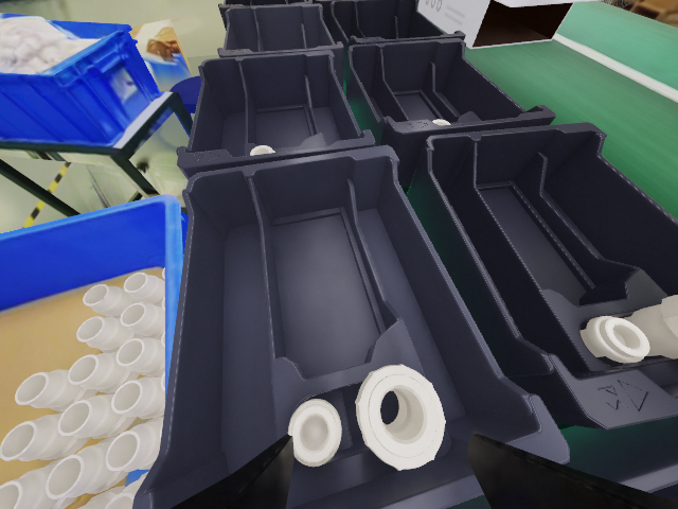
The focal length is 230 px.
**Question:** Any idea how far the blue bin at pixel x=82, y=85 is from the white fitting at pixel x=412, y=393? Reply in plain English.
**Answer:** Somewhere around 934 mm.

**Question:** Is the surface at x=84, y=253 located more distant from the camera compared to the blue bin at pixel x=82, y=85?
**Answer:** No.

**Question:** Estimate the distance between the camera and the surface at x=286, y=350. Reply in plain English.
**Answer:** The surface at x=286, y=350 sits about 202 mm away.

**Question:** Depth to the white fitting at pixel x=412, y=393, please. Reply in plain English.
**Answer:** Somewhere near 121 mm.

